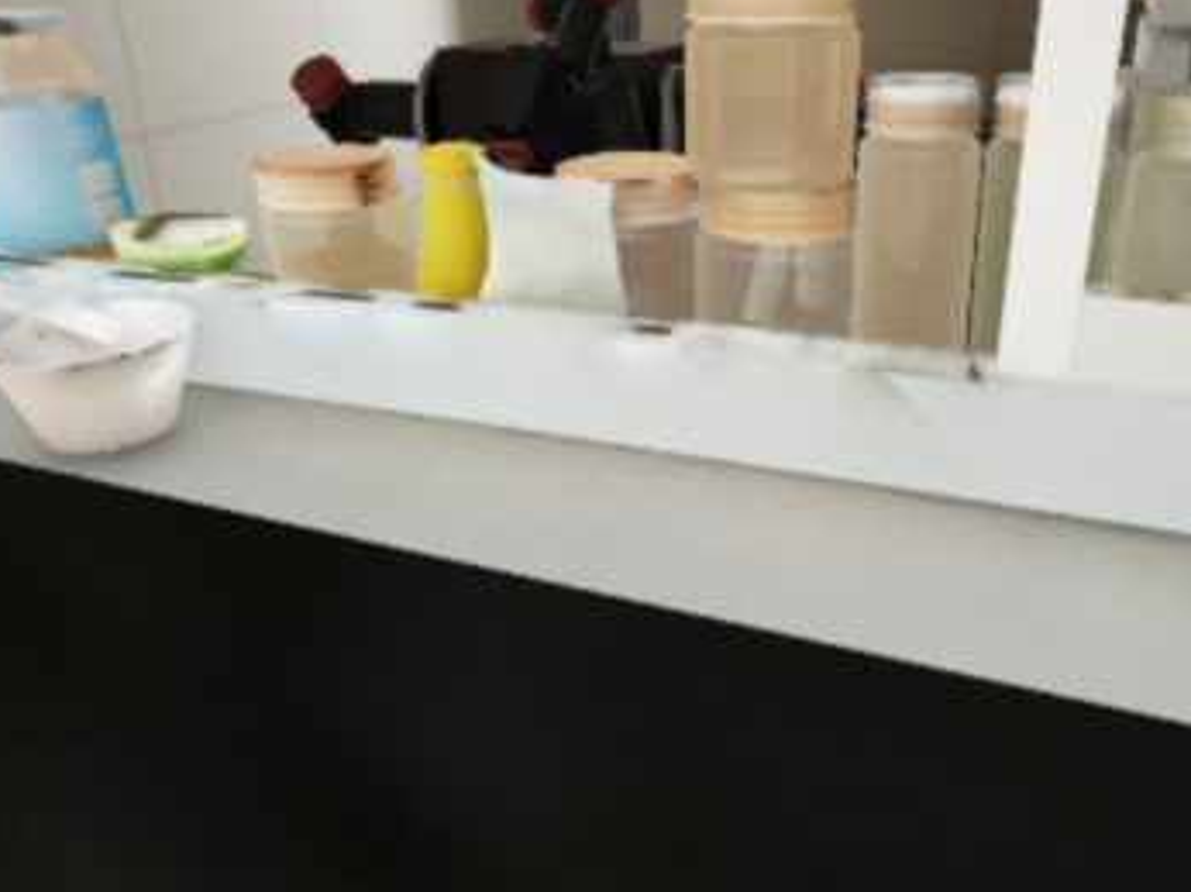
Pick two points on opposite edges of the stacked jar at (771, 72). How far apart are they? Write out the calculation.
True size ≈ 6.3 cm
Opposite edges: (684, 72), (860, 72)
Size in pixels = 860 - 684 = 176 px
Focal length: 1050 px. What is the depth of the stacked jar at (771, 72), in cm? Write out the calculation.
Distance = focal length * true size / size in pixels = 1050 * 6.3 / 176 = 37.6 cm
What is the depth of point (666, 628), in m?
0.32
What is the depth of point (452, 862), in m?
0.41
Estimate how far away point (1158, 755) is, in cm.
27.5
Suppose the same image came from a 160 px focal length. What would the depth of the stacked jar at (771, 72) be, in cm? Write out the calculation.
Distance = focal length * true size / size in pixels = 160 * 6.3 / 176 = 5.7 cm
